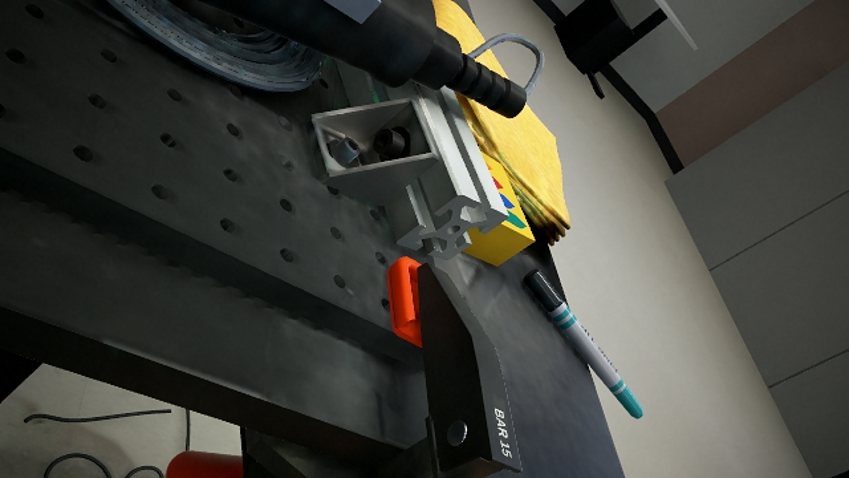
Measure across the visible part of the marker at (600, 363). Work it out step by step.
Real span ≈ 11.5 cm
Edges: (528, 272), (641, 416)
Span in pixels = √((641 - 528)² + (416 - 272)²) = 183 px
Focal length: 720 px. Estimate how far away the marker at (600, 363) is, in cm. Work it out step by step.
Depth = focal length · real span / span in pixels = 720 · 11.5 / 183 = 45.2 cm
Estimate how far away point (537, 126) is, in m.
0.604
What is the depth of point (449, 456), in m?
0.243
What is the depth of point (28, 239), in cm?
19.9
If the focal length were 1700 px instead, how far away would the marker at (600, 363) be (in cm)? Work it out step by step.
Depth = focal length · real span / span in pixels = 1700 · 11.5 / 183 = 106.8 cm
